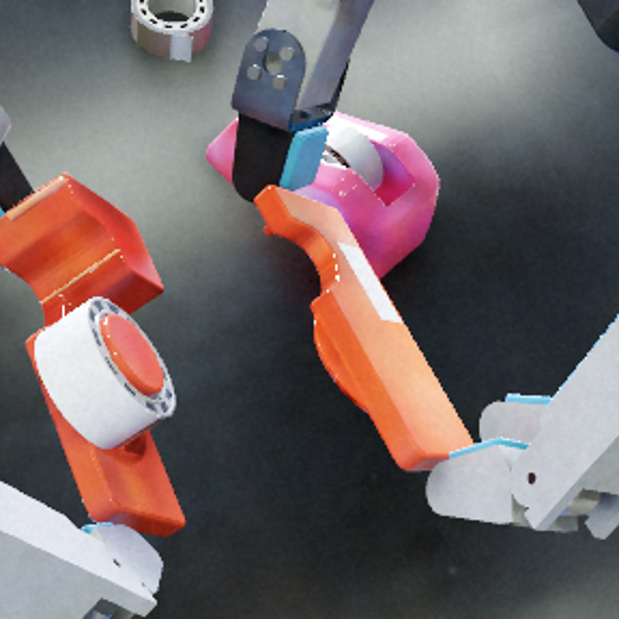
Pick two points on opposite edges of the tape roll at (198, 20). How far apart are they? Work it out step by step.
Actual size ≈ 3.9 cm
Edges: (131, 31), (210, 31)
Size in pixels = 210 − 131 = 79 px
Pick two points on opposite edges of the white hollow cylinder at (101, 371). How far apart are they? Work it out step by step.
Actual size ≈ 3.5 cm
Edges: (64, 316), (143, 434)
Size in pixels = √((143 − 64)² + (434 − 316)²) = 142 px
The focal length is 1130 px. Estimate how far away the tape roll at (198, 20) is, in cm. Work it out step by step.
Depth = focal length × actual size / size in pixels = 1130 × 3.9 / 79 = 55.8 cm
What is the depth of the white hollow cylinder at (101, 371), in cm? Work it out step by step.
Depth = focal length × actual size / size in pixels = 1130 × 3.5 / 142 = 27.9 cm
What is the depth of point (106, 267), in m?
0.306
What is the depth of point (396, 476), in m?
0.459
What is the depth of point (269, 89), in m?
0.317
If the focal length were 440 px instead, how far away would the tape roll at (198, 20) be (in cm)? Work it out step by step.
Depth = focal length × actual size / size in pixels = 440 × 3.9 / 79 = 21.7 cm
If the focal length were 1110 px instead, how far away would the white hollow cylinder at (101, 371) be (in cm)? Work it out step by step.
Depth = focal length × actual size / size in pixels = 1110 × 3.5 / 142 = 27.4 cm
